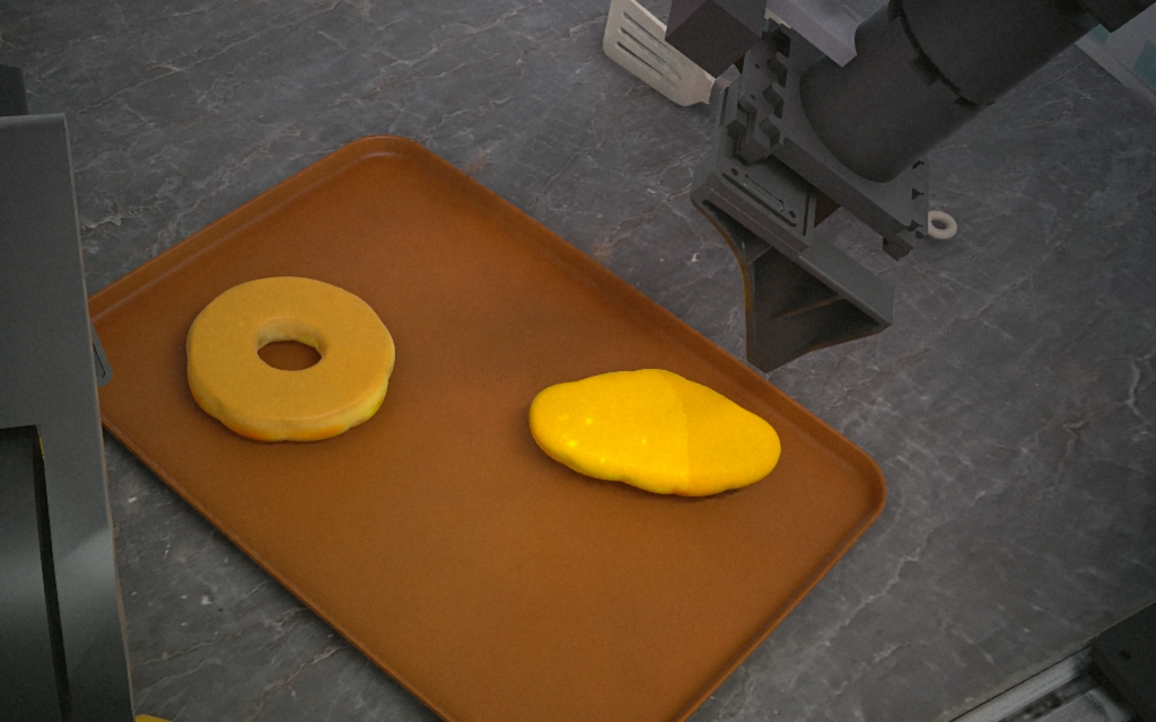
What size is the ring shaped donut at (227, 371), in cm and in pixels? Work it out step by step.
Physical size ≈ 10.3 cm
Edges: (187, 358), (394, 358)
Apparent size = 394 − 187 = 207 px
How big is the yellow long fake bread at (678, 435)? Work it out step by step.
Physical size ≈ 12.4 cm
Edges: (533, 400), (777, 460)
Apparent size = √((777 − 533)² + (460 − 400)²) = 251 px
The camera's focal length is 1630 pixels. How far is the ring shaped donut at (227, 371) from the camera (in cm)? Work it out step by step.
Depth = focal length × physical size ÷ apparent size = 1630 × 10.3 ÷ 207 = 81.1 cm
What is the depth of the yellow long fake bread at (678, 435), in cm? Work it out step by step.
Depth = focal length × physical size ÷ apparent size = 1630 × 12.4 ÷ 251 = 80.5 cm
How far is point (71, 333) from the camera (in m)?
0.29
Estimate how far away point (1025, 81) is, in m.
1.11
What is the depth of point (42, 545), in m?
0.28
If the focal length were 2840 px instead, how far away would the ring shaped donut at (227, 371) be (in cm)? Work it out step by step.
Depth = focal length × physical size ÷ apparent size = 2840 × 10.3 ÷ 207 = 141.3 cm
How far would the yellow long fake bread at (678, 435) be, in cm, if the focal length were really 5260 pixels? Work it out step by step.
Depth = focal length × physical size ÷ apparent size = 5260 × 12.4 ÷ 251 = 259.9 cm
